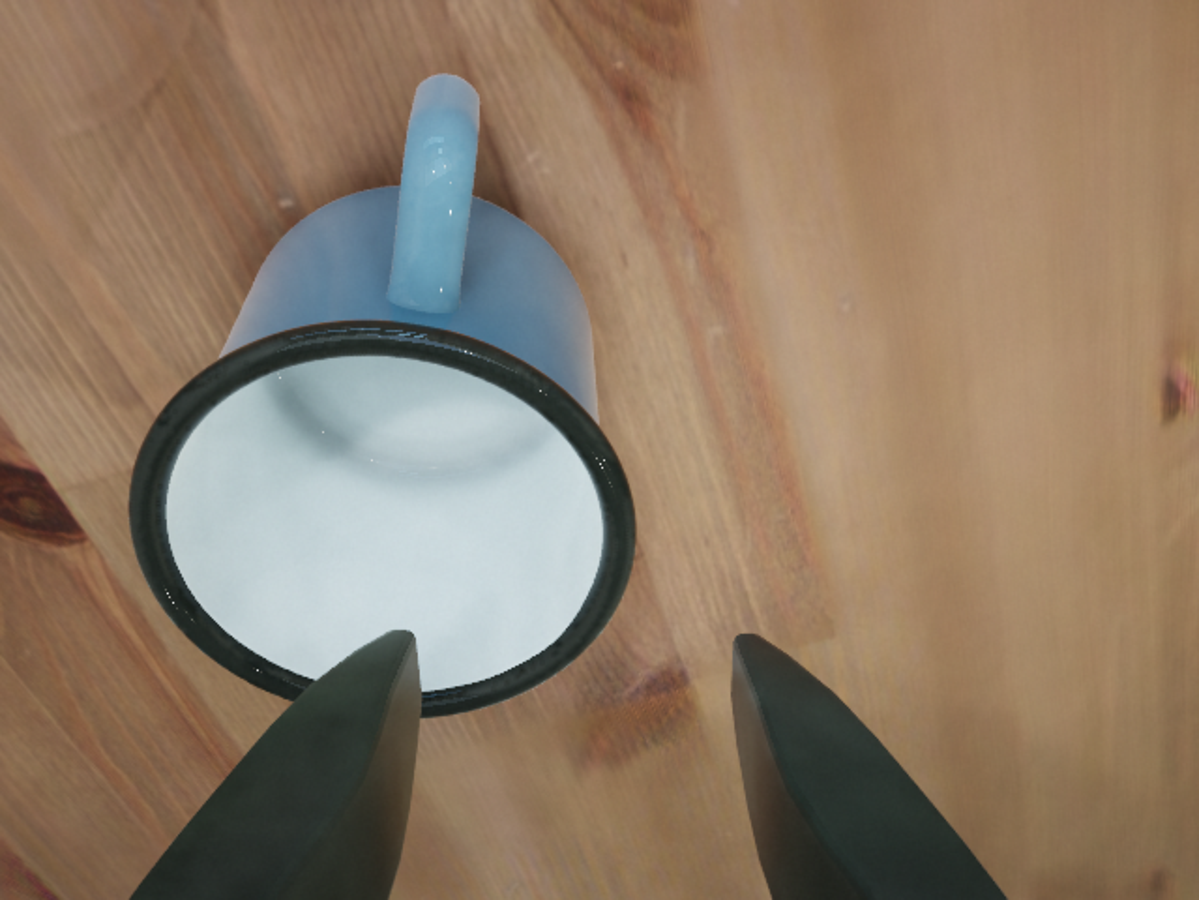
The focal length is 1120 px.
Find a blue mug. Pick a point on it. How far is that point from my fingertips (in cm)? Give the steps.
Where the fingertips would meet: pixel (587, 676), depth ≈ 16.5 cm
Blue mug: pixel (446, 396), depth ≈ 27.8 cm
Forward = object depth − fingertip depth = 27.8 − 16.5 = 11.3 cm
Right of the fingertips ≈ -3.6 cm
Down from the fingertips ≈ -4.7 cm
Total distance = √(forward² + right² + down²) = √(11.3² + (-3.6)² + (-4.7)²) = 12.8 cm
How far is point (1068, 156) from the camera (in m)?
0.251
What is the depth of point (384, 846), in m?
0.141
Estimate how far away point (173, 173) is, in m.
0.244
